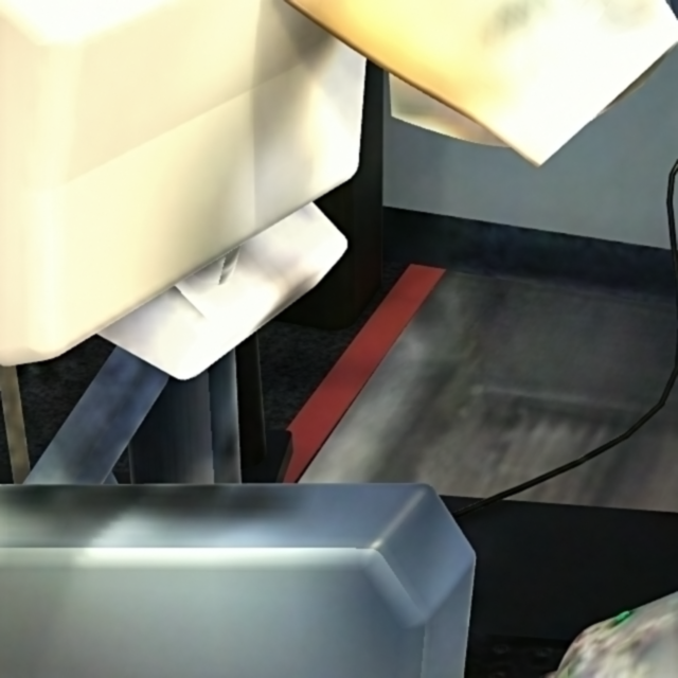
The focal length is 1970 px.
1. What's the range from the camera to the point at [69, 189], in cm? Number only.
39.1
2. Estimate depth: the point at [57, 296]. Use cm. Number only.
40.0
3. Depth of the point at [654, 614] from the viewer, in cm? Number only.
98.5
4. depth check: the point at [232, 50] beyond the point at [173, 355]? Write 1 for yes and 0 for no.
0
